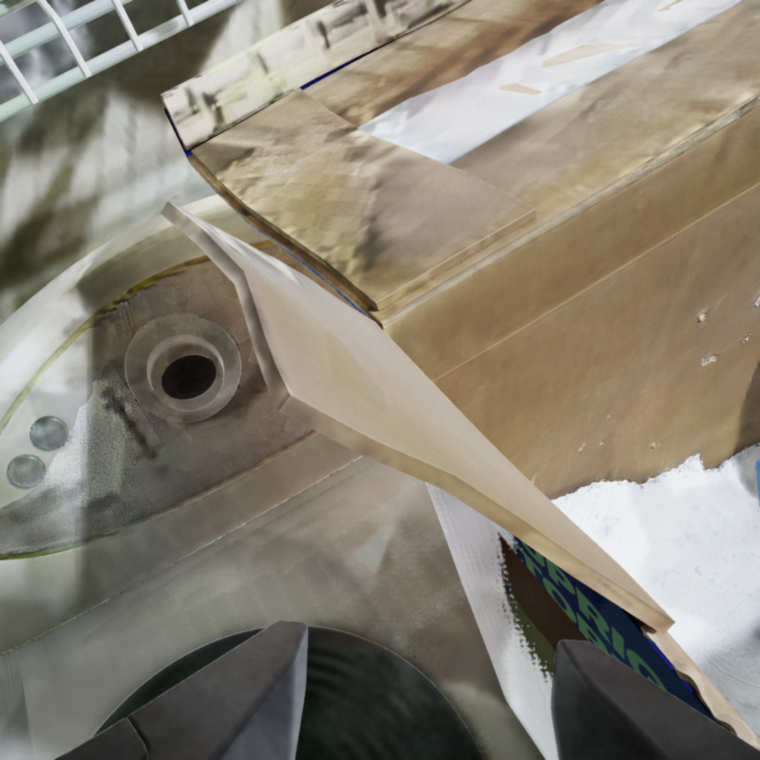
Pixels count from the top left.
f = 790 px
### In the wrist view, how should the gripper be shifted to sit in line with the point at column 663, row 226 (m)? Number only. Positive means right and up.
[0.075, 0.061]

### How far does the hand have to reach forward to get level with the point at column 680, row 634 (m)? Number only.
0.218

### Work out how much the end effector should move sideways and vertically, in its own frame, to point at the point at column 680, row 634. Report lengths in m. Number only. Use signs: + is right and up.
[0.115, -0.109]

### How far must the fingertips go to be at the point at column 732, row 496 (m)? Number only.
0.308

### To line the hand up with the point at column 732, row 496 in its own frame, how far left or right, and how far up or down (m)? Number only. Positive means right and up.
[0.151, -0.062]

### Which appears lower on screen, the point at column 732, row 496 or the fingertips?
the fingertips

